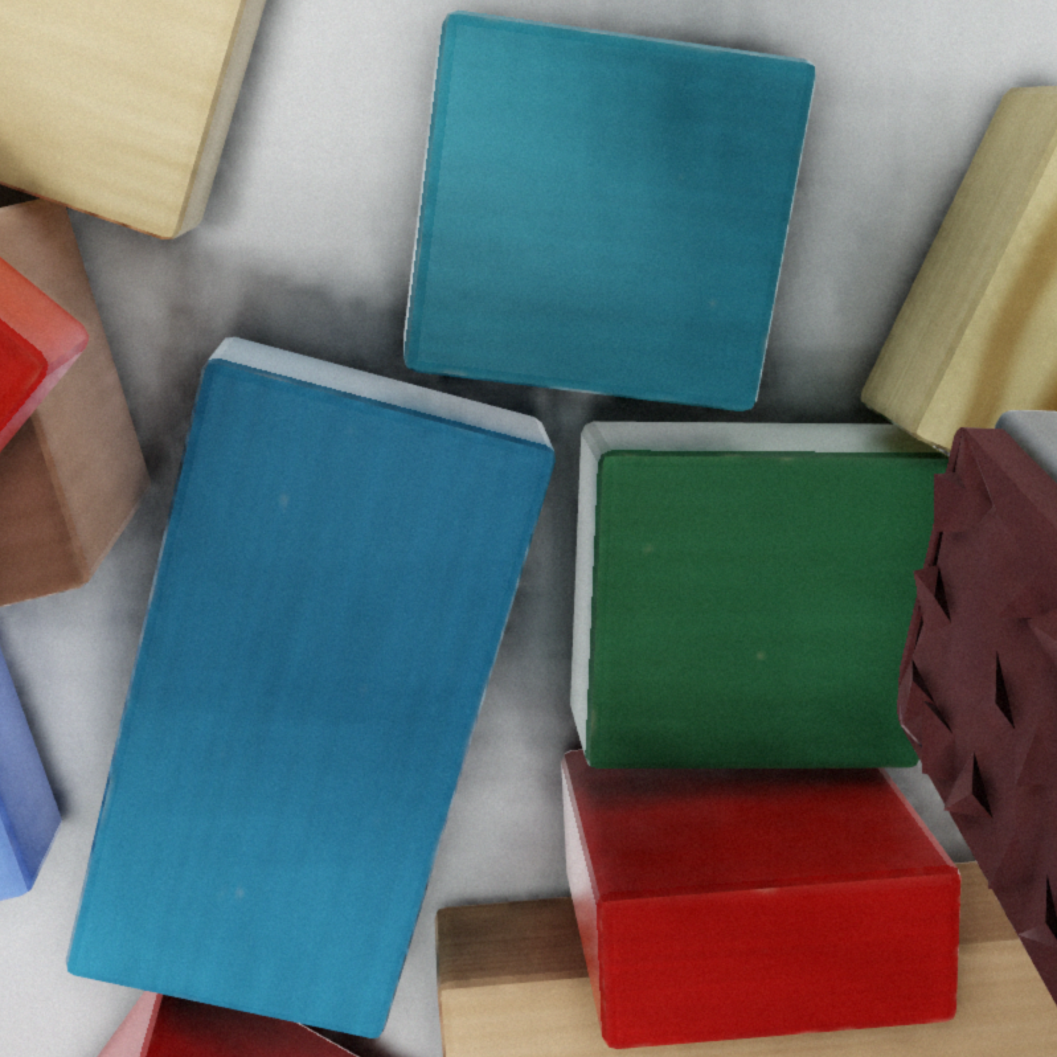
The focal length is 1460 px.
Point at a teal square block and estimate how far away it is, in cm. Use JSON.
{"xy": [647, 224], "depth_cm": 11.5}
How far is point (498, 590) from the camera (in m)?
0.12
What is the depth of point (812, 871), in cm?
11.7
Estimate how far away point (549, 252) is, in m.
0.12
